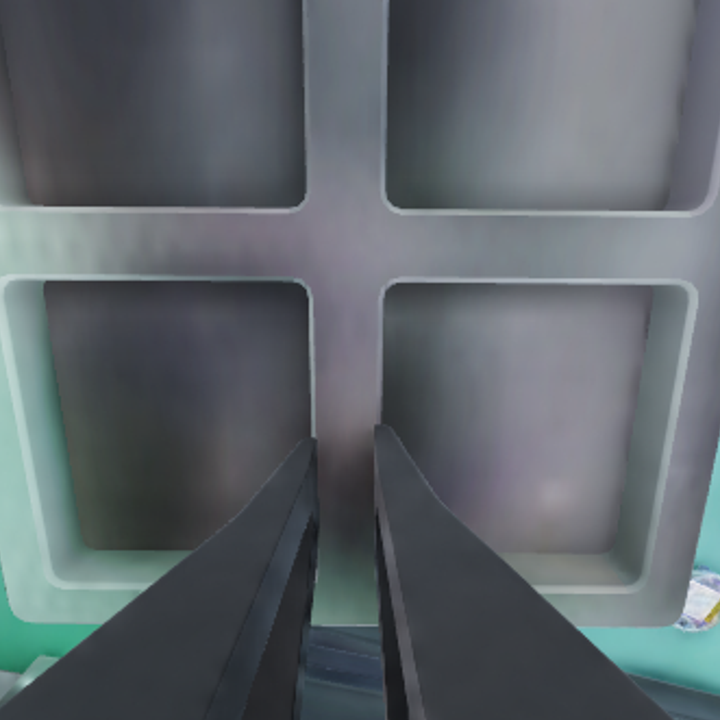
Query: what depth is the point at (238, 475) at
[inches]
Result: Depth: 4.7 inches.
Query: Seen from the camera, which is farther off, the point at (612, 497) or the point at (225, 266)?
Result: The point at (612, 497) is further away.
Query: how far is it the point at (629, 575) to the point at (238, 475)
[inches]
Result: About 3.6 inches apart.
Query: Estimate how far the point at (677, 133) lies from the point at (225, 266) in the physical scene. [inches]
Result: About 3.6 inches, straight-line.
Query: How far does the camera sit from the point at (629, 575) (inches)?
Result: I'd estimate 4.4 inches.
